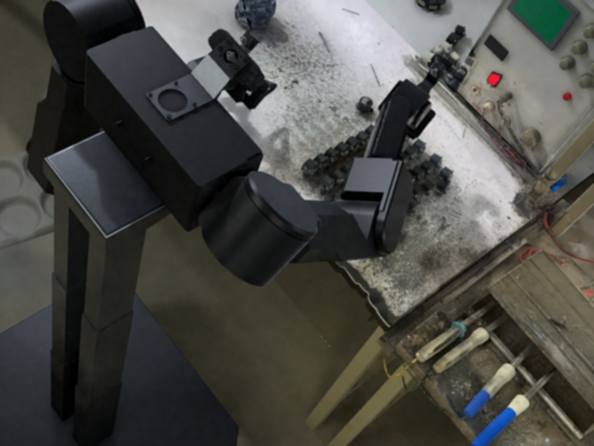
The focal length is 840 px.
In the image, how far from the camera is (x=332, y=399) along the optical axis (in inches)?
87.31

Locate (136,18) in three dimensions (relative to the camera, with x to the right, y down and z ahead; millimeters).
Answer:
(-234, -299, 1222)

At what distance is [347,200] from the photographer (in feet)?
4.786

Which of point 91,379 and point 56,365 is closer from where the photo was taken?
point 91,379

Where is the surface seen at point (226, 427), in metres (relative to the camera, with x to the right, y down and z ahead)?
(-0.178, 0.514, 2.111)

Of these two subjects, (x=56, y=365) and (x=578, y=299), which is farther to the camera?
(x=56, y=365)

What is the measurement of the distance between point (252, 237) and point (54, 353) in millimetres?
845

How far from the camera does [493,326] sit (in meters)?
1.613

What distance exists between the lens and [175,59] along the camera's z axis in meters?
1.174

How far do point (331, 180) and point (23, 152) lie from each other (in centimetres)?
130.0

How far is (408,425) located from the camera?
8.188 ft

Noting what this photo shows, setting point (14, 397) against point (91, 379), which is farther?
point (14, 397)

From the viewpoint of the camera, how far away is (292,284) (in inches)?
104.27

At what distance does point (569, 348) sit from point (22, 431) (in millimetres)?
1263

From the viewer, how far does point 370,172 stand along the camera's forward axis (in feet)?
4.817

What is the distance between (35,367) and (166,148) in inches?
46.53

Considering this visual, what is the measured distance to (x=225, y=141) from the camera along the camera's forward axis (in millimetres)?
1121
